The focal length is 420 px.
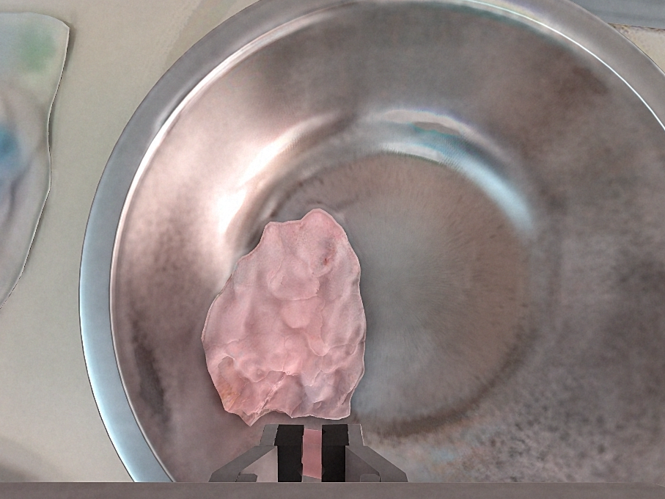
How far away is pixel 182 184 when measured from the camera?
0.210 metres

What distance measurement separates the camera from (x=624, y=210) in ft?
0.684

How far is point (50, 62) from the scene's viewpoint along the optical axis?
0.859 feet

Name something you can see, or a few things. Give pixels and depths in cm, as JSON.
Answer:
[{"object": "pink lumpy mass", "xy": [302, 277], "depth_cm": 23.8}]

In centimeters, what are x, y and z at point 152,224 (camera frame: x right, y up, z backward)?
(-8.8, 1.2, -20.2)

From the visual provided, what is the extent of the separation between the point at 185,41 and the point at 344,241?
0.533 ft

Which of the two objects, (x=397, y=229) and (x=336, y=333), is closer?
(x=336, y=333)

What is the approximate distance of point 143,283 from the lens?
201mm

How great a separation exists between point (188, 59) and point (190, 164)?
0.048m

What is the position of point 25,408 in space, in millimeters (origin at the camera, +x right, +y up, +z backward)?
(-194, -100, -262)

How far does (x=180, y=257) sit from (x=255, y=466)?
12.5 cm

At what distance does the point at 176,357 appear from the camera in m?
0.213

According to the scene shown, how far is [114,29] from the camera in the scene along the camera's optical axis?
0.266 metres

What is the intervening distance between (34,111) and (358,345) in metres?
0.249

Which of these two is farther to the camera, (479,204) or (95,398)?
(479,204)

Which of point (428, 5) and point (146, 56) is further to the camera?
point (146, 56)

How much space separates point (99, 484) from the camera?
0.351ft

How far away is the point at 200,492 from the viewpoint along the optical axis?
103 millimetres
